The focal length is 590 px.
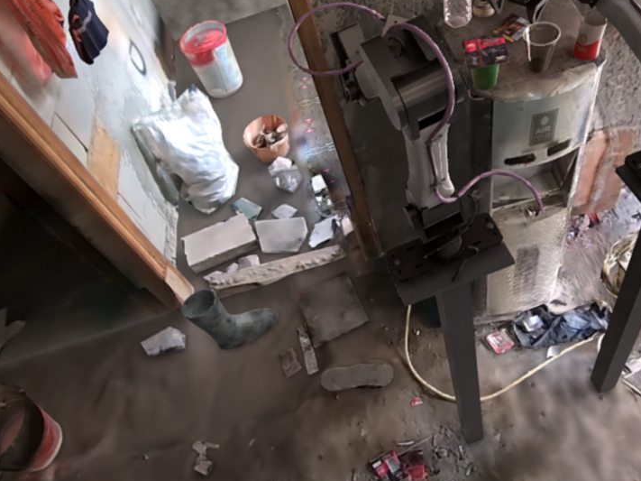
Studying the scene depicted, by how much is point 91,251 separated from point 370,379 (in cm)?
110.3

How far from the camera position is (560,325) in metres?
2.056

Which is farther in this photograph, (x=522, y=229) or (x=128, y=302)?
(x=128, y=302)

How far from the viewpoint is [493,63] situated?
3.963 ft

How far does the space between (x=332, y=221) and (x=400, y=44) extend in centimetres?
182.2

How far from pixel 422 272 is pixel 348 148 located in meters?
0.922

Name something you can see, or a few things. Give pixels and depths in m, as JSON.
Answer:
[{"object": "coiled cable", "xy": [621, 249], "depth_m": 2.148}, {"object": "broken slab", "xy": [296, 235], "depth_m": 2.626}, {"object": "narrow rectangular strip", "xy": [310, 362], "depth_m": 2.286}, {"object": "rubber boot", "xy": [228, 326], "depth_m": 2.300}, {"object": "orange bucket", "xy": [268, 138], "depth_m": 3.094}, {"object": "white sack", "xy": [212, 171], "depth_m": 2.788}]

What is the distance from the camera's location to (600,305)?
2045mm

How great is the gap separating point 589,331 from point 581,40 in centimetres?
114.4

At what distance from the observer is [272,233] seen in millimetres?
2657

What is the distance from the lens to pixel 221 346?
7.907ft

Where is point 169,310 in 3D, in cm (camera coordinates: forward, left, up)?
(255.6, 65.1, -30.2)

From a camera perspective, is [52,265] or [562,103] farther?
[52,265]

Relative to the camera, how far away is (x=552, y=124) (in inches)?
52.61

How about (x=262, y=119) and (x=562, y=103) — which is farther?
(x=262, y=119)

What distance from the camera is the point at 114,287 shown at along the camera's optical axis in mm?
2354

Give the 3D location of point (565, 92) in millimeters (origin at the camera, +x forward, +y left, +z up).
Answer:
(1264, -524, 316)

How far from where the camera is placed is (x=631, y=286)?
139.9cm
